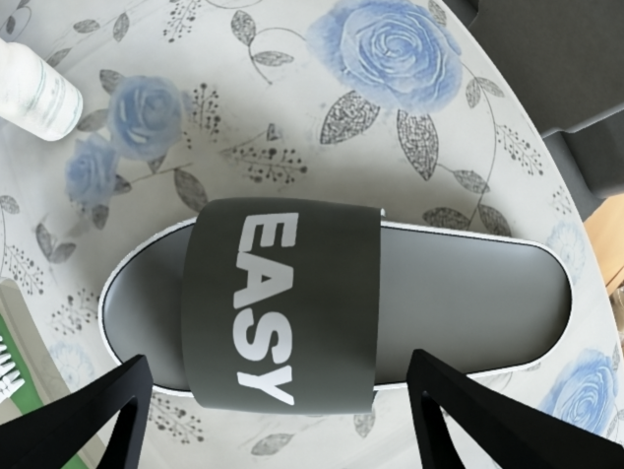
Robot self-check: advance 8 inches in gripper direction; still short of the white bottle at pixel 31,77? Write 1 for yes and 0 for no.
0
left or right for the white bottle at pixel 31,77
Left.
How much more forward travel do the fingers need to be level with the green scrub brush at pixel 6,363? Roughly is fine.
2 inches.
right of the claw: the green scrub brush at pixel 6,363? Write 1 for yes and 0 for no.
0
gripper cam: up or down to line up with the white bottle at pixel 31,77?
Up.
Is the gripper pointing at the point at 200,282 tightly enough, meaning within 0.6 inches? Write 1 for yes and 0 for no.
0
to reach the point at 504,361 the gripper should move how much each direction in its frame
Roughly is fine.
Right by 5 inches, down by 2 inches, forward by 2 inches.
